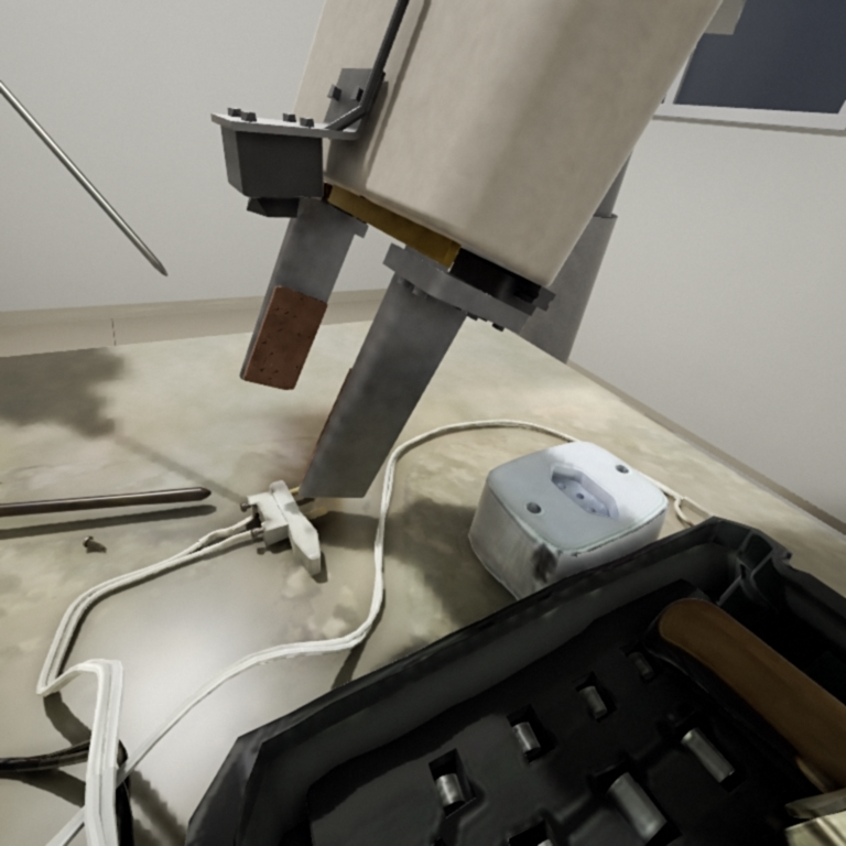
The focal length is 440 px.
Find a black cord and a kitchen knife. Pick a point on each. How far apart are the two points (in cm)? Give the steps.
Black cord: pixel (21, 763), depth ≈ 13.9 cm
Kitchen knife: pixel (730, 673), depth ≈ 16.3 cm
Gap in the image plane ≈ 24.1 cm
Depth gap = 16.3 - 13.9 = 2.4 cm
Distance = √(gap in the image plane² + depth gap²) = √(24.1² + 2.4²) = 24.2 cm
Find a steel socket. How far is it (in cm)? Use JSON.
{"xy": [448, 783], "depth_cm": 14.2}
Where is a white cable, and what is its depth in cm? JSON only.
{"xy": [107, 776], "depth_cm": 9.7}
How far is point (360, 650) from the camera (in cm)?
18.8
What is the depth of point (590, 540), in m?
0.19
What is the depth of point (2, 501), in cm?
22.7
